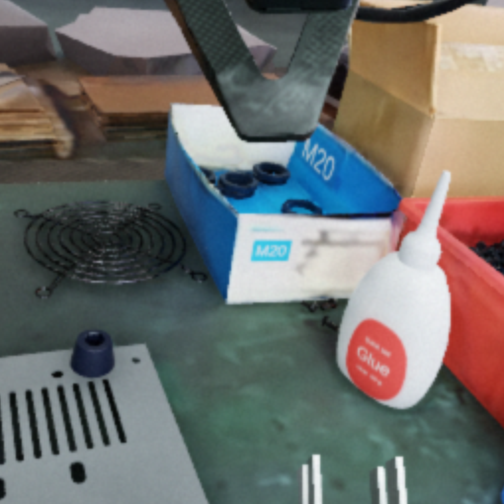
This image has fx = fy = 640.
Would the white glue bottle at (x=398, y=366) make it through a 8 cm-wide passage? (yes/no) yes
So how far away from us is the white glue bottle at (x=398, y=366) in this picture in centimeters? Depth: 26.9 cm.
